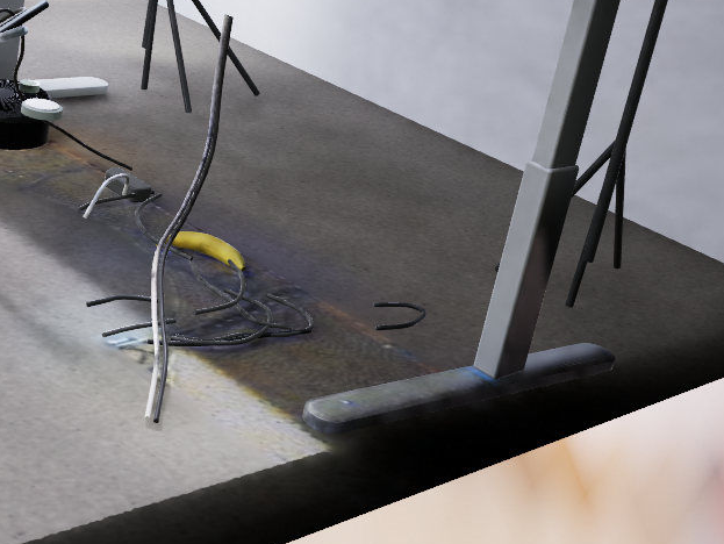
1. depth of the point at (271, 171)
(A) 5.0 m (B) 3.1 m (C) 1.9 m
B
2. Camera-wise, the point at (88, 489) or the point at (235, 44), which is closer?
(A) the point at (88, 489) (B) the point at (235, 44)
A
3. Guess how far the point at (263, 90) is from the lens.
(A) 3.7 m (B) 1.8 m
A
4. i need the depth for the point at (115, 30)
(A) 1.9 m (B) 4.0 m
B
